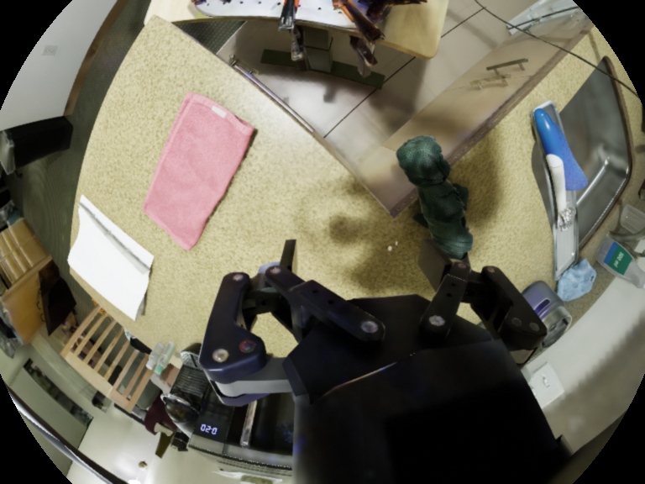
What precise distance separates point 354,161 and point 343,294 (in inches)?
34.48

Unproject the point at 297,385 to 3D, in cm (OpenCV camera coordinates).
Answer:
(-0.8, 4.4, 6.4)

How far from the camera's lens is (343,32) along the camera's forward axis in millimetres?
344

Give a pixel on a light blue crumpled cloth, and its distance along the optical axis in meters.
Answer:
(584, 279), 0.374 meters

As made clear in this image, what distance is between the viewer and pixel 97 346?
70.3 centimetres

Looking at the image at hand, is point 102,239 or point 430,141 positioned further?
point 102,239

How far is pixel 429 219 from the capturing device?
1.134 ft

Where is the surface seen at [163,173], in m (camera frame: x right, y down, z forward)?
(-0.287, -0.123, 0.354)

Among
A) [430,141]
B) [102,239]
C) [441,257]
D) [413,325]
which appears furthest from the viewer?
[102,239]

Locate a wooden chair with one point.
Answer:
(123,401)

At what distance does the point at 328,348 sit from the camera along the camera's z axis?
0.076m

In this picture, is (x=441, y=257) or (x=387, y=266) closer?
(x=441, y=257)

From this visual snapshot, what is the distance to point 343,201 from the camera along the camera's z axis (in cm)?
38.0

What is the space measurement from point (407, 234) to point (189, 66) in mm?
476

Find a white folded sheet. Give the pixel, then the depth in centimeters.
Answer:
(107,260), 45.3 centimeters

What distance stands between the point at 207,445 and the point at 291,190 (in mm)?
523

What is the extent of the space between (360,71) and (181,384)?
38.22 inches

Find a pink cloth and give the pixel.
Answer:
(222, 137)

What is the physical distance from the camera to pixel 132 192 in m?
0.378

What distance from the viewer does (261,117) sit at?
0.322m

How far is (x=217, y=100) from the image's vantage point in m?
0.307
